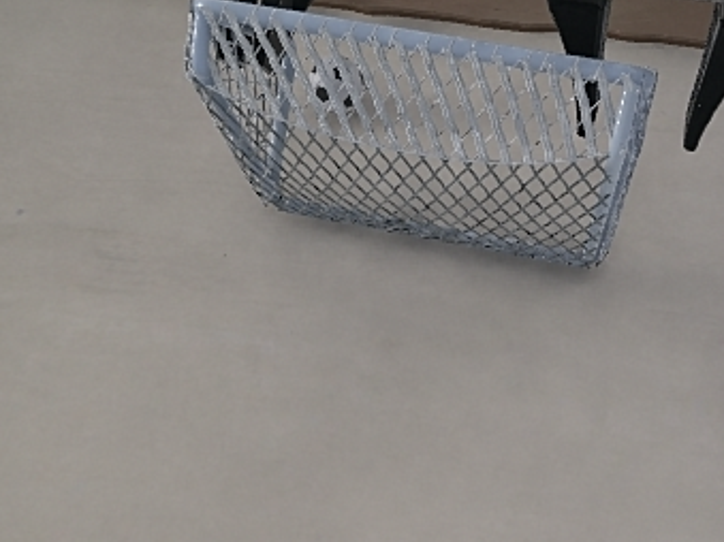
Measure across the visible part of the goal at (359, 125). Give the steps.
Real span ≈ 18.8 cm
Opposite edges: (201, 99), (634, 170)
Span in the image = √((634 - 201)² + (170 - 99)²) = 439 px
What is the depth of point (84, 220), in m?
0.478
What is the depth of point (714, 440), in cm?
40.2
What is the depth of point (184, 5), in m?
0.619
